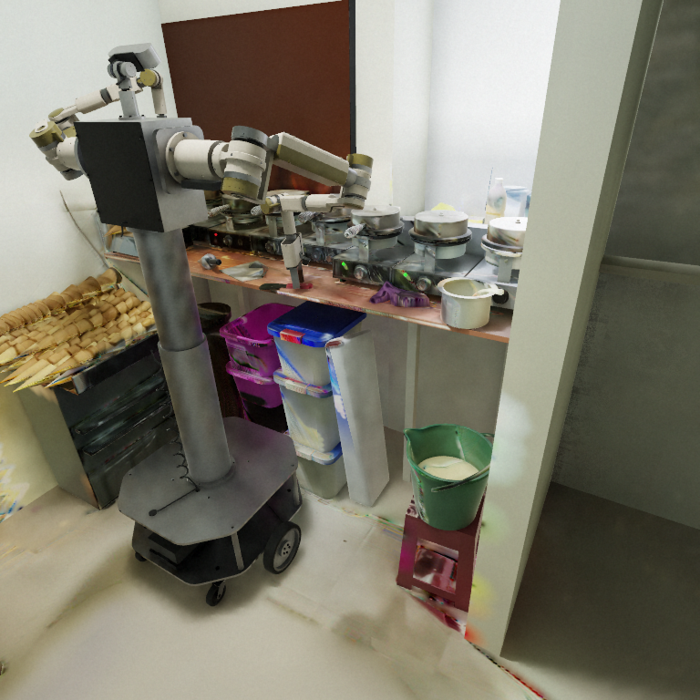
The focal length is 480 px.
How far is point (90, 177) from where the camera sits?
1.331 meters

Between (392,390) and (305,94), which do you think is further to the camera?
(392,390)

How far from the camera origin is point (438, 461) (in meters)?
1.692

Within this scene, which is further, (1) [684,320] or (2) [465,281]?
(1) [684,320]

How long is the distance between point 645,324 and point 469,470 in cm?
86.3

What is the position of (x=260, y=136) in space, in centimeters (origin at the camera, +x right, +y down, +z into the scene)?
(-21.0, -50.0, 111.3)

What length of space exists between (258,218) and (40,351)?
1050 millimetres

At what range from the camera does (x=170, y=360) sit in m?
1.540

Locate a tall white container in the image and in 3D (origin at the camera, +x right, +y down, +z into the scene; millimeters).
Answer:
(365, 475), at (69, 541, 2056)

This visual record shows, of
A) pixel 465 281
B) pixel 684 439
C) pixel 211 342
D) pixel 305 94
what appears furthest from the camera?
pixel 211 342

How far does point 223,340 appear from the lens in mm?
2284

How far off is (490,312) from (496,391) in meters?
0.757

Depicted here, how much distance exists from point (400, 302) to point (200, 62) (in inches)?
63.66

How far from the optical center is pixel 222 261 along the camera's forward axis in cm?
210.6

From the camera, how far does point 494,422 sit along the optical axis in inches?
90.06

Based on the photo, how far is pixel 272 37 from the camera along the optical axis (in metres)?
2.019

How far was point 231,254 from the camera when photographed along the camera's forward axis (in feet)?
7.172

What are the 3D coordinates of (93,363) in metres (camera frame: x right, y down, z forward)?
(-1.012, 0.052, 1.878)
